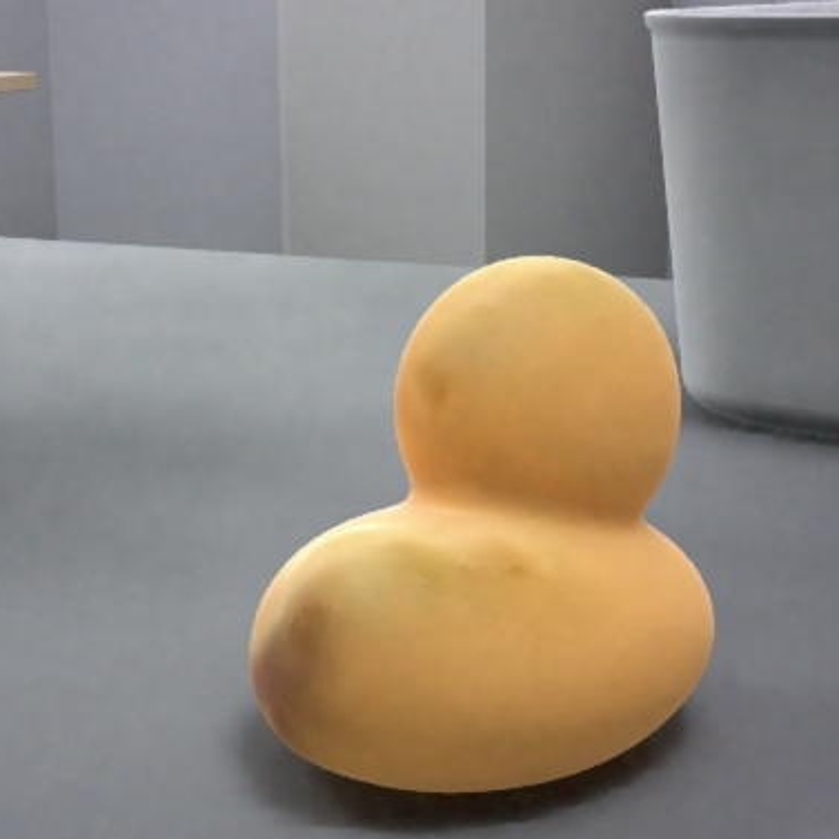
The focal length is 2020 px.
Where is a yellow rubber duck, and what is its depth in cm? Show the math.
Location: (510, 381)
Edges: (396, 787), (658, 325)
Size in the image = sqrt((658 - 396)^2 + (787 - 325)^2) = 531 px
Real size ≈ 7.2 cm
Depth = focal length * real size / size in the image = 2020 * 7.2 / 531 = 27.4 cm
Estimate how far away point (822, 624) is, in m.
0.326
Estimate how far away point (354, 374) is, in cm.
53.6
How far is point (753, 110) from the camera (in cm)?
43.5
